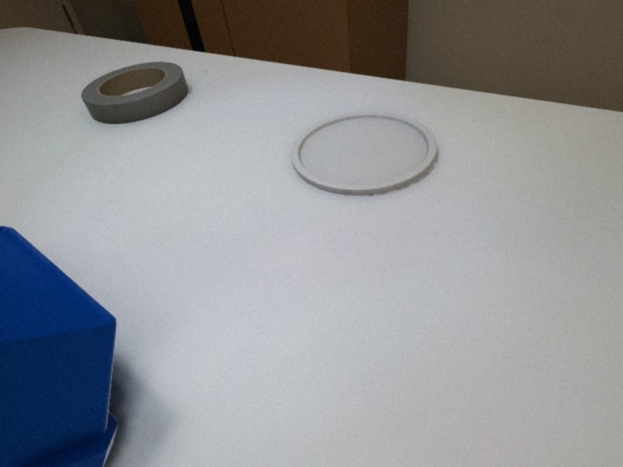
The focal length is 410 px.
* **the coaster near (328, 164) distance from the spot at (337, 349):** 140 millimeters
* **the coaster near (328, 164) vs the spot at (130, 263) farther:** The coaster near (328, 164)
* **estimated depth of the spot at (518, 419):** 148 millimeters
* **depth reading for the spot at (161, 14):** 1489 millimeters
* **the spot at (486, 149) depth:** 273 millimeters
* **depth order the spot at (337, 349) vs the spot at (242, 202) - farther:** The spot at (242, 202)
